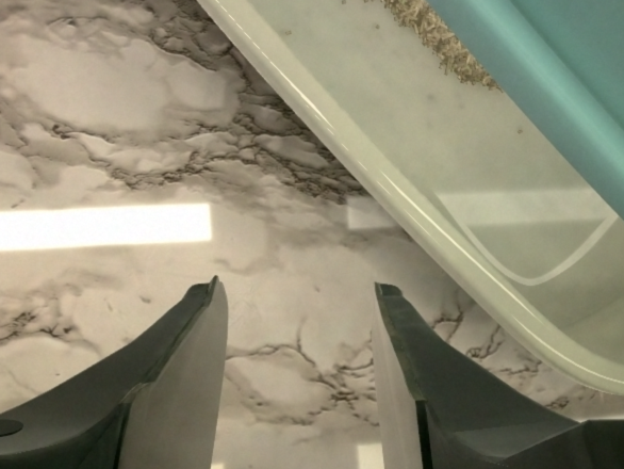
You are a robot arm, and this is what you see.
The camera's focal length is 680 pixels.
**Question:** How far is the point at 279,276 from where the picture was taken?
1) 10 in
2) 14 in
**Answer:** 2

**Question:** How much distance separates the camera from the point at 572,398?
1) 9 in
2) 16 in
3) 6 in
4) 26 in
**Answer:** 2

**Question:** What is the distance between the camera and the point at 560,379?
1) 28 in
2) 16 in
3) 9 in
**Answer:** 2

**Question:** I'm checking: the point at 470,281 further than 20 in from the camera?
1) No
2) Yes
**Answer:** 1

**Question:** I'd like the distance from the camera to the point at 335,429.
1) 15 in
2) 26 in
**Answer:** 1

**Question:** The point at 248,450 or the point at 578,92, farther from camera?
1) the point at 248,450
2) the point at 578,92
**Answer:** 1

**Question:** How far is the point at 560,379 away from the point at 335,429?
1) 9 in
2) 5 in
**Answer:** 2

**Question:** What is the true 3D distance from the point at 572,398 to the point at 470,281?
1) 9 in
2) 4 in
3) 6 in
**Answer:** 3

